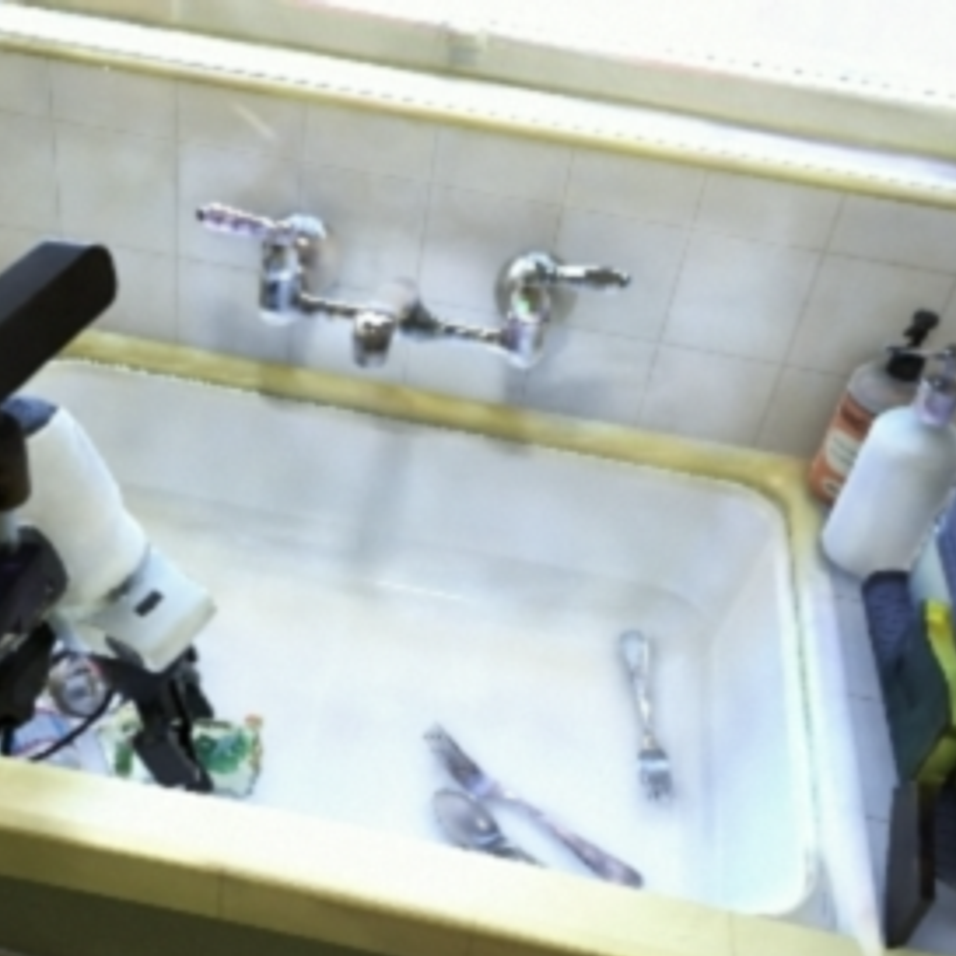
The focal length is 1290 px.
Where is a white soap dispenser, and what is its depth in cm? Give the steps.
Position in the image: (887, 537)
Edge pixels: (853, 574), (928, 424)
Span in pixels = √((928 − 853)² + (574 − 424)²) = 168 px
Physical span ≈ 13.8 cm
Distance from the camera = focal length × physical span / span in pixels = 1290 × 13.8 / 168 = 106.0 cm
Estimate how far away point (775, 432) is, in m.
1.166
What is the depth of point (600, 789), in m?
1.098
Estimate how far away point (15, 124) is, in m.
1.106
